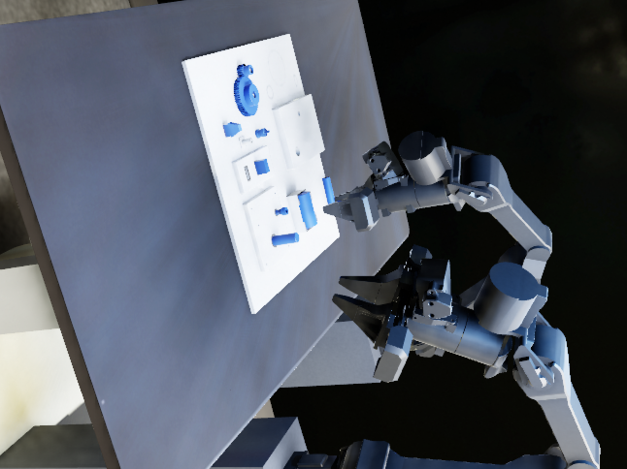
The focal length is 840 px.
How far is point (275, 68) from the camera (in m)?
1.430
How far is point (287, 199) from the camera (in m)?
1.405
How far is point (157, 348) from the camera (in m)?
1.043
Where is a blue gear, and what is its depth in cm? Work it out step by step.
Position in the image: (241, 96)
Endpoints: (243, 75), (249, 116)
Size in the image = sqrt((249 - 243)^2 + (116 - 75)^2) = 41 px
Real size ≈ 6.4 cm
Distance = focal length * real size / size in the image = 840 * 6.4 / 41 = 131.1 cm
